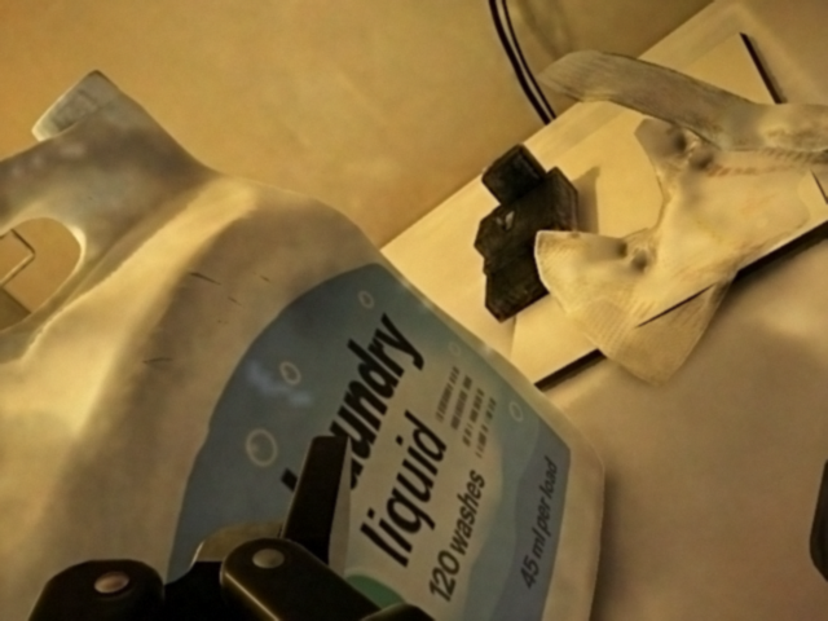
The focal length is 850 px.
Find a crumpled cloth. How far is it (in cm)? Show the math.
Location: (753, 159)
Opposite edges: (624, 368), (696, 79)
Size in pixels = sqrt((696 - 624)^2 + (368 - 79)^2) = 298 px
Actual size: about 14.9 cm
Distance = focal length * actual size / size in pixels = 850 * 14.9 / 298 = 42.5 cm
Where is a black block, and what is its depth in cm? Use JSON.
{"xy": [546, 196], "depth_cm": 56.5}
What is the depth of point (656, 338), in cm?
40.9
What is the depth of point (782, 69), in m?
0.541
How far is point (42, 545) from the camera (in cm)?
19.4
